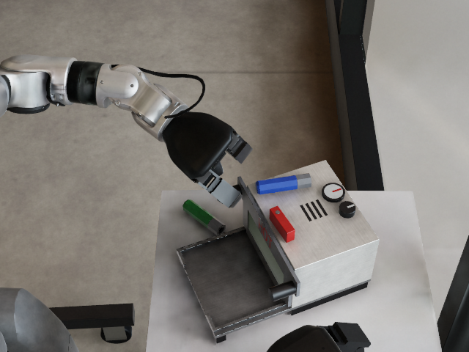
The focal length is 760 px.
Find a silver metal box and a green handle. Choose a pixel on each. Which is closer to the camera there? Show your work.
Silver metal box: at (338, 251), depth ≈ 99.1 cm
Green handle: at (187, 205), depth ≈ 117.2 cm
Comparison: 99.1 < 117.2
Closer to the camera: silver metal box
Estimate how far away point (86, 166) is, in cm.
225.2
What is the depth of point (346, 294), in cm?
108.2
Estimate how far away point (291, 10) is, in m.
2.747
